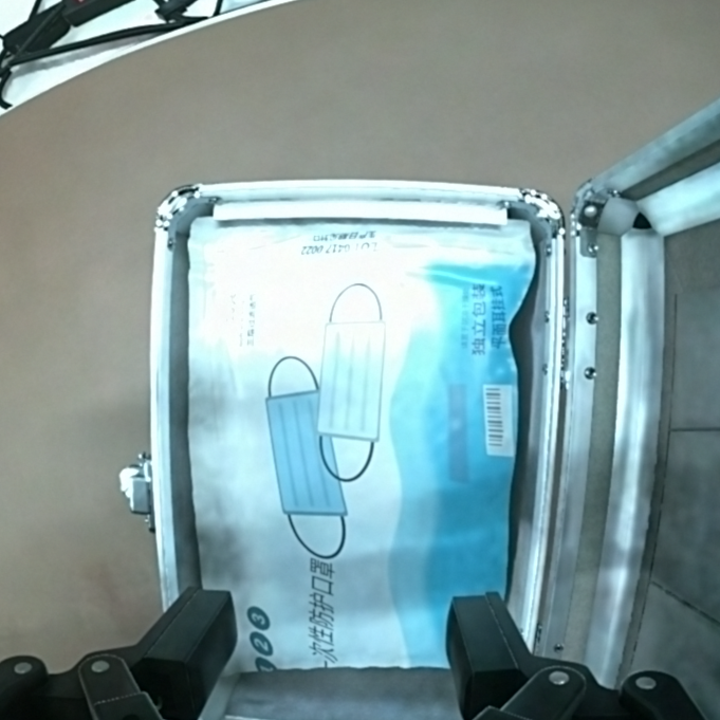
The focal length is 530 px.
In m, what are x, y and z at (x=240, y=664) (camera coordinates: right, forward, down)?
(-0.064, 0.238, 0.157)

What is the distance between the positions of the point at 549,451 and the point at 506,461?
0.03 m

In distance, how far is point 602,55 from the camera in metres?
0.31

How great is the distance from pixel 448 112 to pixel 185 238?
0.19 meters

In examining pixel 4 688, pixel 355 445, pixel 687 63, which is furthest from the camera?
pixel 687 63

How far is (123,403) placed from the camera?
12.64 inches

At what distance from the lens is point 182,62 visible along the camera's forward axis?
0.32 m

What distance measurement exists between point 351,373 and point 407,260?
0.168 ft

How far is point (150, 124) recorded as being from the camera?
0.32m

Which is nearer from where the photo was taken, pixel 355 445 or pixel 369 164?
pixel 355 445

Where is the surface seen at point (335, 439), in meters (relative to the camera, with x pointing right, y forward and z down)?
(-0.010, 0.215, 0.033)

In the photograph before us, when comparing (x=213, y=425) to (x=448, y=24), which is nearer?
(x=213, y=425)

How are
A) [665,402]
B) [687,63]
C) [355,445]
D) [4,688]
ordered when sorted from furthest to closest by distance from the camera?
[687,63] → [355,445] → [665,402] → [4,688]

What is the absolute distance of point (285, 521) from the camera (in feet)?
0.72

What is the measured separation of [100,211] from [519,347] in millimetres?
282

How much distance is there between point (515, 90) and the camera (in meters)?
0.31

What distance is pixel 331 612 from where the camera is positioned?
225mm

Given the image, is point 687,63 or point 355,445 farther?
point 687,63

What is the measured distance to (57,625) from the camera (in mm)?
323

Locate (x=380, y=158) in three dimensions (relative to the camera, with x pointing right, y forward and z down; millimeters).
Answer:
(12, 315, -127)

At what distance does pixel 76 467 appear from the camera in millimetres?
322

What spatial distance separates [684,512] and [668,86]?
1.061ft

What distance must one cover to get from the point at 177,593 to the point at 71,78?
14.42 inches
